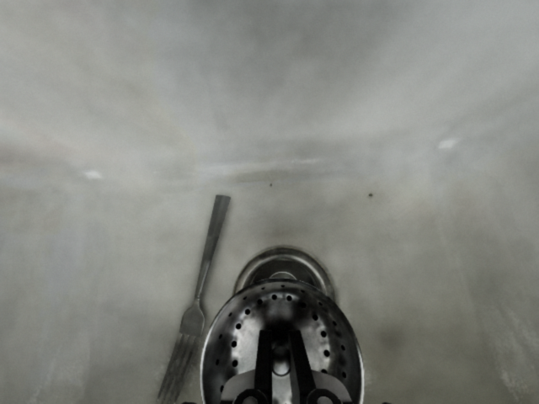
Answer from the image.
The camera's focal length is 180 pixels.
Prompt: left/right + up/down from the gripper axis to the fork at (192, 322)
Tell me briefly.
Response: Move 0.089 meters left and 0.037 meters down.

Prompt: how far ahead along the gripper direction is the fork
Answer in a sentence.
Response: In the pointing direction, the distance still to close between the jaws and the fork is 0.095 meters.

